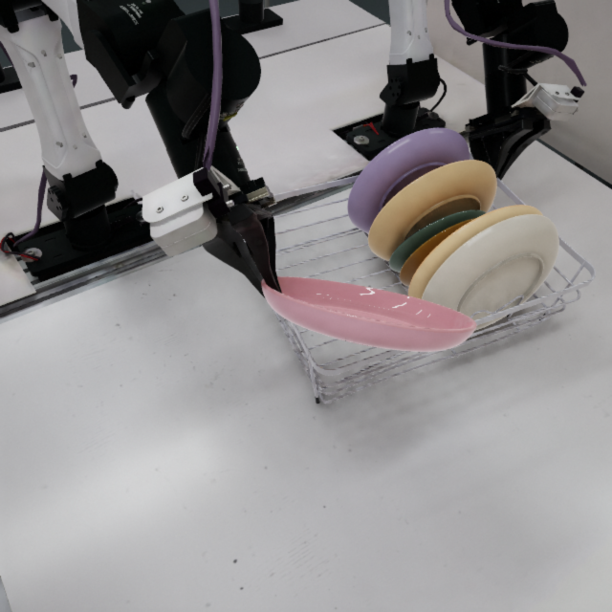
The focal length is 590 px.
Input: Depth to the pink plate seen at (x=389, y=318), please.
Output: 59.2 cm
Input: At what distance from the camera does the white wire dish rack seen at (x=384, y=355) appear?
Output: 65.5 cm
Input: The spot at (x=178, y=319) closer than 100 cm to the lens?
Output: yes
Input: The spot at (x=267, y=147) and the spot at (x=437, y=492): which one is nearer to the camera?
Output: the spot at (x=437, y=492)
